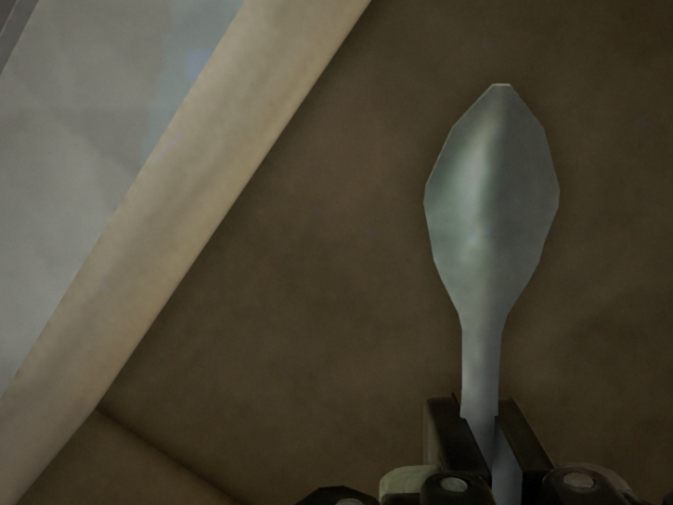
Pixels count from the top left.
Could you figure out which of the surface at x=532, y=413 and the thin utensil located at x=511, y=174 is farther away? surface at x=532, y=413
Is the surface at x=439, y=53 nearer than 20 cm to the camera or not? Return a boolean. true
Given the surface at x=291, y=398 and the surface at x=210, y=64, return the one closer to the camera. surface at x=210, y=64
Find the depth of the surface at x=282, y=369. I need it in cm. 19.4
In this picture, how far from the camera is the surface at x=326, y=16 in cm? 10.4
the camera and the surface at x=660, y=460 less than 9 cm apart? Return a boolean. false
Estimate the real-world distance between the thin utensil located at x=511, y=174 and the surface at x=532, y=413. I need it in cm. 8.4
